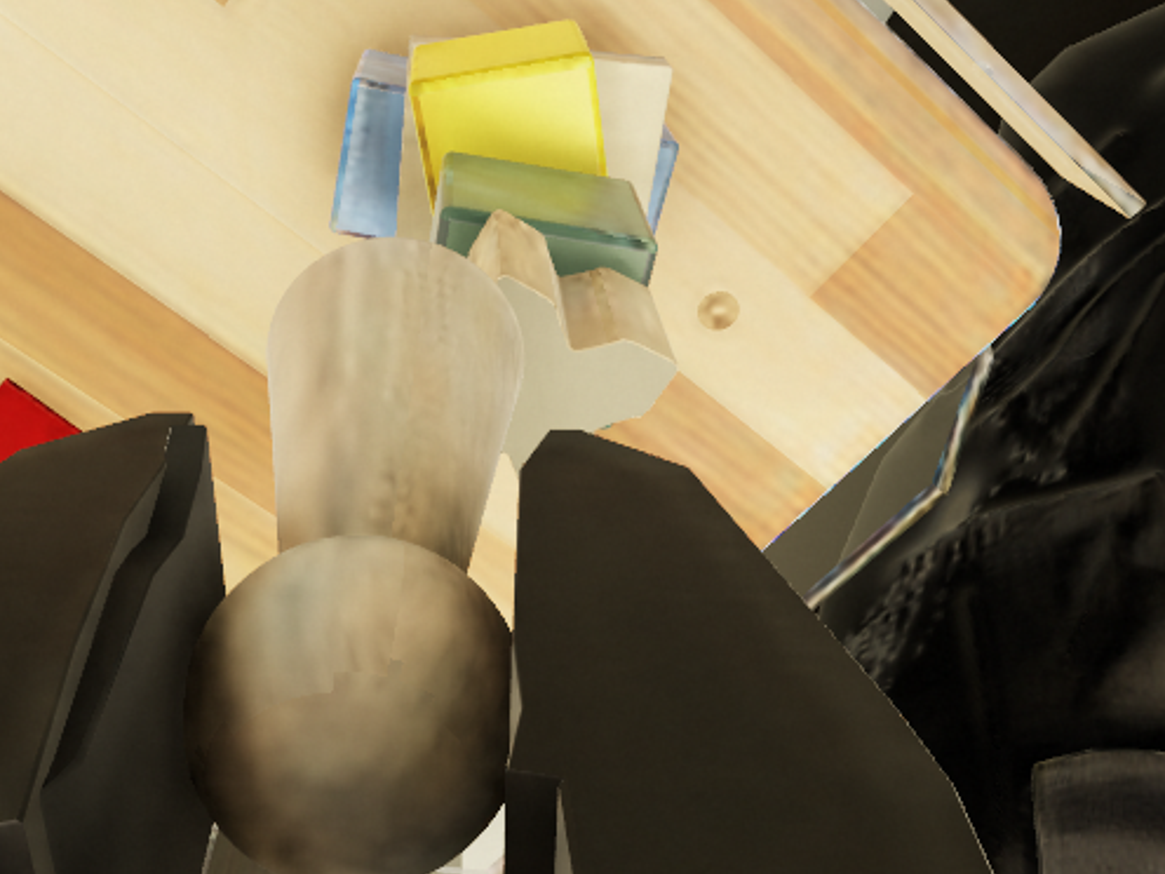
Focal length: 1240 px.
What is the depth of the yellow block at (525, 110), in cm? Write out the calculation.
Real span ≈ 2.8 cm
Endpoints: (415, 132), (598, 97)
Span in pixels = sqrt((598 - 415)^2 + (132 - 97)^2) = 186 px
Distance from the camera = focal length * real span / span in pixels = 1240 * 2.8 / 186 = 18.7 cm
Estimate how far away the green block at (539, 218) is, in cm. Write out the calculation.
Real span ≈ 2.9 cm
Endpoints: (437, 202), (655, 238)
Span in pixels = sqrt((655 - 437)^2 + (238 - 202)^2) = 221 px
Distance from the camera = focal length * real span / span in pixels = 1240 * 2.9 / 221 = 16.3 cm
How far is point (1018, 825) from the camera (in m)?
0.38
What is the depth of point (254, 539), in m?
0.30
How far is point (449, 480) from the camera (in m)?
0.09
